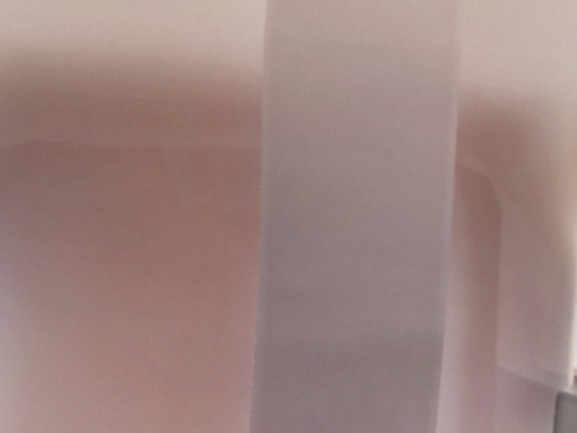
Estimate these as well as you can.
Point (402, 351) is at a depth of 6.5cm.
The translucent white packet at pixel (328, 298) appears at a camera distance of 6.3cm.
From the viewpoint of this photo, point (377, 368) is 6.5cm away.
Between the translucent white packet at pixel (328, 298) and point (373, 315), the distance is 0.4cm.
